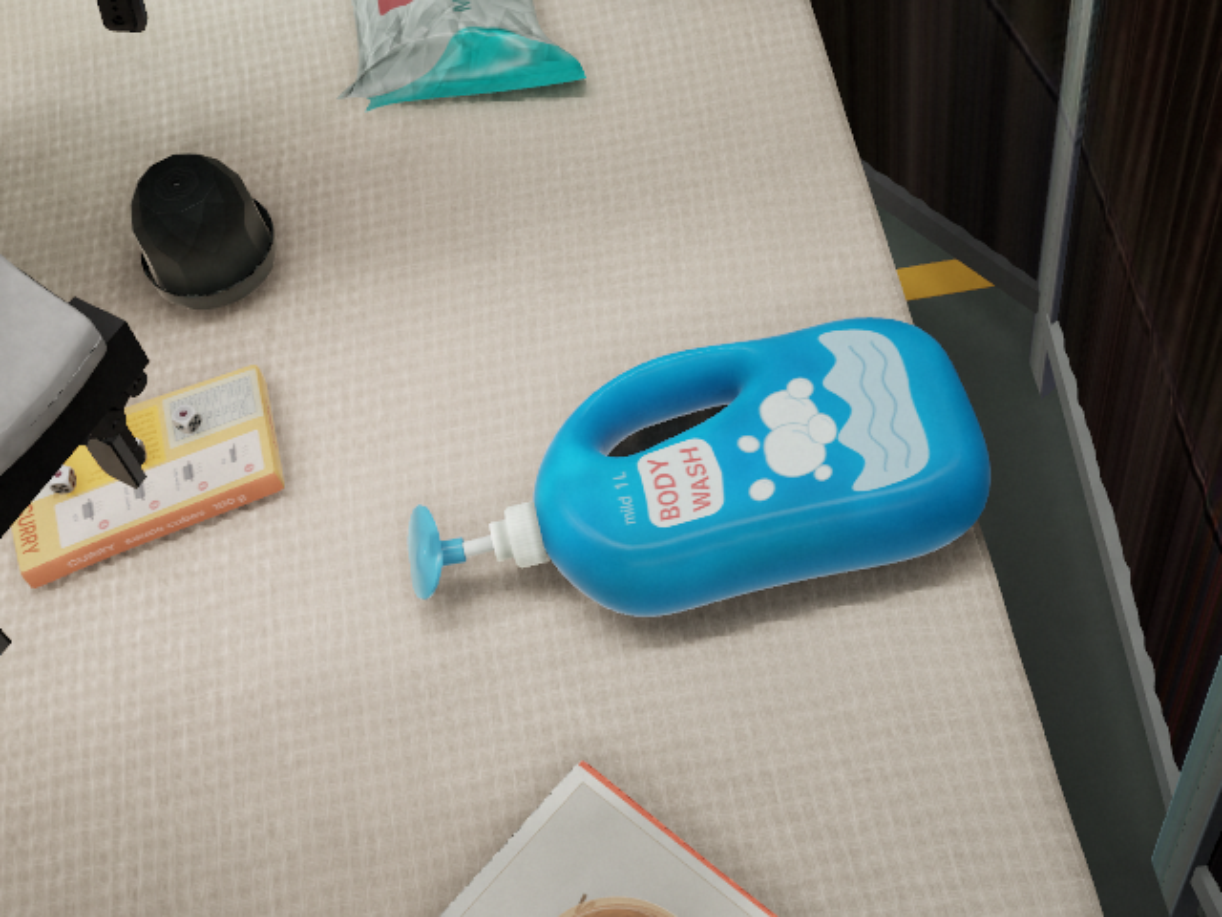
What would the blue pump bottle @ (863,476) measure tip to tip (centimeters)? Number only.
22.4
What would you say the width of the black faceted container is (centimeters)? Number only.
6.9
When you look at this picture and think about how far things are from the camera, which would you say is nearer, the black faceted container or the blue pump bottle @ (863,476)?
blue pump bottle
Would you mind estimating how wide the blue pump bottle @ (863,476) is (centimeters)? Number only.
13.2
